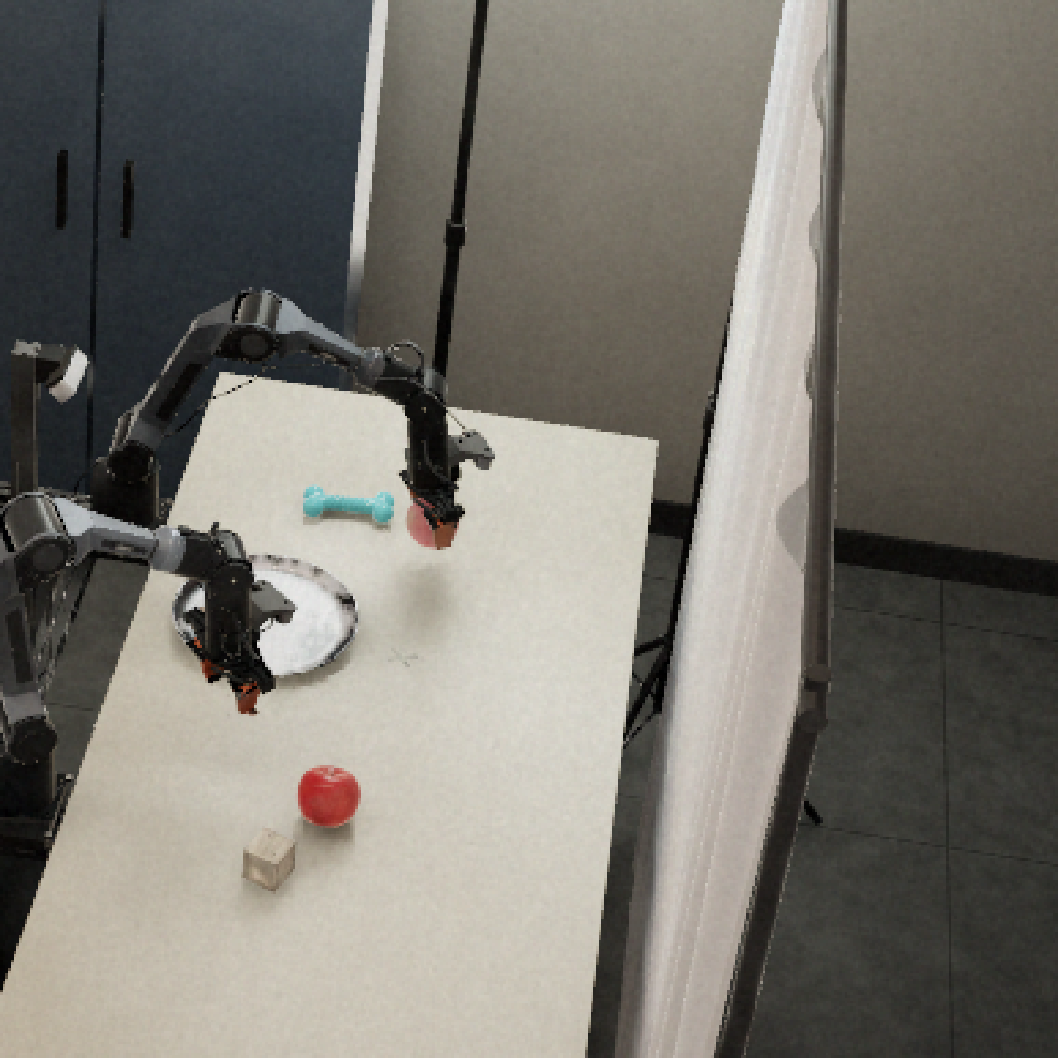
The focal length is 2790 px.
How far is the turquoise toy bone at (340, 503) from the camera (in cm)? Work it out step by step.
Actual size ≈ 13.1 cm
Edge pixels: (303, 499), (393, 509)
Apparent size = sqrt((393 - 303)^2 + (509 - 499)^2) = 91 px
Distance = focal length * actual size / apparent size = 2790 * 13.1 / 91 = 401.6 cm
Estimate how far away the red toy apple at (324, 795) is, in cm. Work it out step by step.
Actual size ≈ 7.8 cm
Edge pixels: (298, 795), (360, 795)
Apparent size = 360 - 298 = 62 px
Distance = focal length * actual size / apparent size = 2790 * 7.8 / 62 = 351.0 cm
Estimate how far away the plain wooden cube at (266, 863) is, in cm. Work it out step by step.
Actual size ≈ 6.7 cm
Edge pixels: (257, 882), (281, 834)
Apparent size = sqrt((281 - 257)^2 + (882 - 834)^2) = 54 px
Distance = focal length * actual size / apparent size = 2790 * 6.7 / 54 = 346.2 cm
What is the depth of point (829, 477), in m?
2.238
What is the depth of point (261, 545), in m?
4.019
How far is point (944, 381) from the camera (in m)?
5.108
